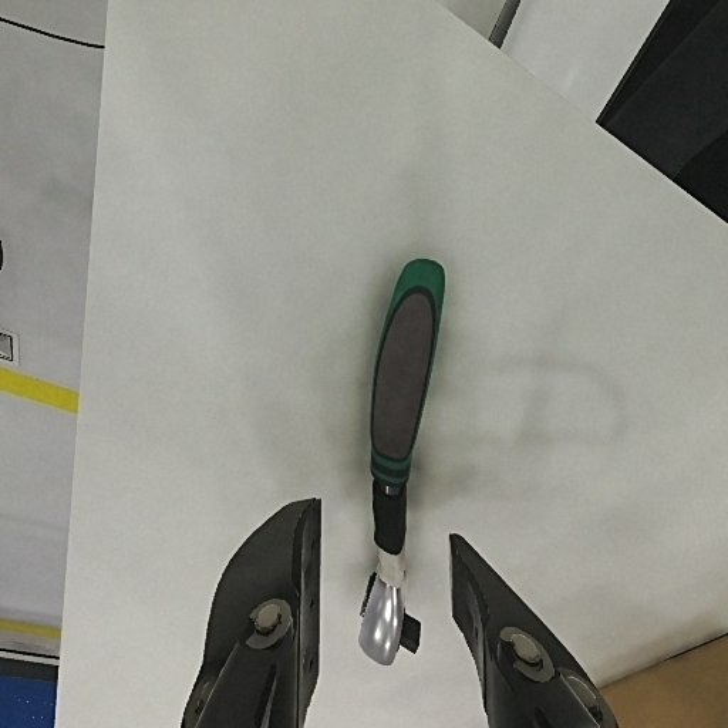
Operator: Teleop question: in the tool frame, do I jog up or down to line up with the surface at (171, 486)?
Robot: To aim directly at the surface at (171, 486), the end effector must shift, in its own frame, up.
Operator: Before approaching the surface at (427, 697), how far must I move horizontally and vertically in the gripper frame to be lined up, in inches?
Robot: Aligning the claw with the surface at (427, 697) in the gripper's frame takes 1.9 inches to the right and 8.4 inches down.
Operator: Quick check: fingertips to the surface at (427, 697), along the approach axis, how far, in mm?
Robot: About 112 millimetres.
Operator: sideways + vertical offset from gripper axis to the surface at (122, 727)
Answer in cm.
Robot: Move the gripper 22.4 centimetres to the left and 23.7 centimetres down.
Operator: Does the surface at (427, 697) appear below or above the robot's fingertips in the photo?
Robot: In the photo, the surface at (427, 697) is below the robot's fingertips.
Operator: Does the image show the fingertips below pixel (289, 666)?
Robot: No.
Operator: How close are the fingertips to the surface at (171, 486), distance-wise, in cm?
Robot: 11.1 centimetres, roughly.
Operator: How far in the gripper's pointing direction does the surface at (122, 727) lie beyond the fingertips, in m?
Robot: About 0.112 metres.
